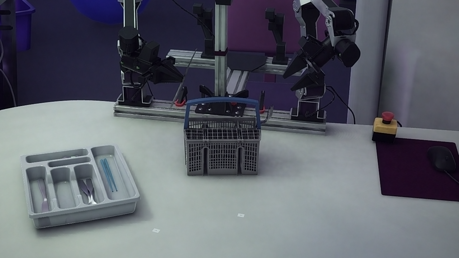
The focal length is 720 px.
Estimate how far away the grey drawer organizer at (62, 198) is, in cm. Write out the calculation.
Real span ≈ 28.7 cm
Edge pixels: (25, 192), (132, 176)
Apparent span = sqrt((132 - 25)^2 + (192 - 176)^2) = 108 px
Depth = focal length * real span / apparent span = 720 * 28.7 / 108 = 191.3 cm
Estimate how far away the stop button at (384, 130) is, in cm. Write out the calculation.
Real span ≈ 9.8 cm
Edge pixels: (383, 142), (386, 111)
Apparent span = sqrt((386 - 383)^2 + (142 - 111)^2) = 31 px
Depth = focal length * real span / apparent span = 720 * 9.8 / 31 = 227.6 cm
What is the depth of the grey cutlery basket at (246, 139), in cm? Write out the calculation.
Real span ≈ 23.1 cm
Edge pixels: (222, 97), (222, 175)
Apparent span = 175 - 97 = 78 px
Depth = focal length * real span / apparent span = 720 * 23.1 / 78 = 213.2 cm
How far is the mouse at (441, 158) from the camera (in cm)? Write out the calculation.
Real span ≈ 6.6 cm
Edge pixels: (432, 163), (452, 154)
Apparent span = sqrt((452 - 432)^2 + (163 - 154)^2) = 22 px
Depth = focal length * real span / apparent span = 720 * 6.6 / 22 = 216.0 cm
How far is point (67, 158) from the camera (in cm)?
209.6
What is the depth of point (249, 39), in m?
3.376
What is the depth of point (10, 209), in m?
1.941
